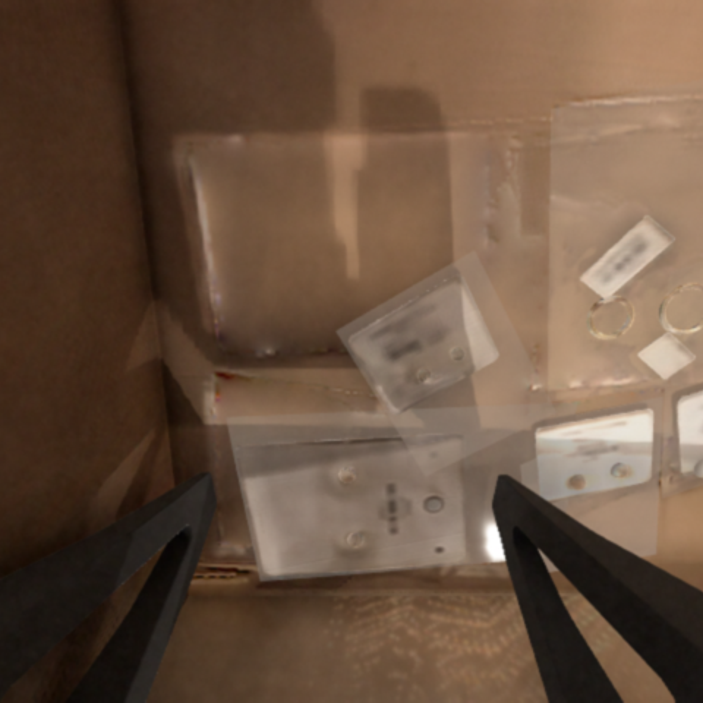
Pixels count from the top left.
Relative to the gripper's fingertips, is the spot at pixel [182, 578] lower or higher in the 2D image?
lower

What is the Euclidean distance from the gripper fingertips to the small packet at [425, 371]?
4.4 centimetres

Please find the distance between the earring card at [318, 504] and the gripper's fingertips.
2.1 centimetres

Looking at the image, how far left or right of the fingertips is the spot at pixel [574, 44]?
5.9 centimetres to the right

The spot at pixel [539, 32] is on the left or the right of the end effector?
right

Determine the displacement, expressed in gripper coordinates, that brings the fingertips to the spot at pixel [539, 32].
5.0 centimetres to the right, 12.6 centimetres up, 2.9 centimetres forward

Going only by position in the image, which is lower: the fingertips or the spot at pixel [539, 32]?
the fingertips

